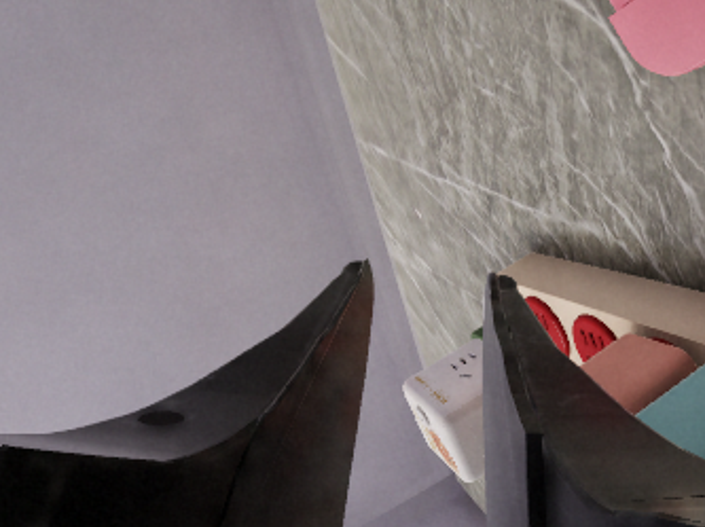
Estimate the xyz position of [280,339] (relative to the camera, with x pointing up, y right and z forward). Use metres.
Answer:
(-0.012, -0.011, 0.101)

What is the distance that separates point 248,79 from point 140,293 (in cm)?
20.9

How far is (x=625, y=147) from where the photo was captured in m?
0.238

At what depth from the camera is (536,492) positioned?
69mm

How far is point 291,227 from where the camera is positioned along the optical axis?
2.018ft

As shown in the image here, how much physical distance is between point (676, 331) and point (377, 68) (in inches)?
11.09

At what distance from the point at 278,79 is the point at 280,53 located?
2.2 cm

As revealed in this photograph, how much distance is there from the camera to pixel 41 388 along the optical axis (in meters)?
0.565

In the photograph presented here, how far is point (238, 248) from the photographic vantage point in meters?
0.599

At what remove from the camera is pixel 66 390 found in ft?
1.901

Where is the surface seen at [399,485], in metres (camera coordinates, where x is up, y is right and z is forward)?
(-0.313, 0.062, 0.893)

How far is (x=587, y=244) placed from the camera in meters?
0.297

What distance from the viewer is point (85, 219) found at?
51.5cm

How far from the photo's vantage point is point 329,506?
0.110m

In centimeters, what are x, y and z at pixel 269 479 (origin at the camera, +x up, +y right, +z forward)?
(-2.6, -1.0, 7.7)

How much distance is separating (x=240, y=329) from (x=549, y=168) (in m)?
0.415
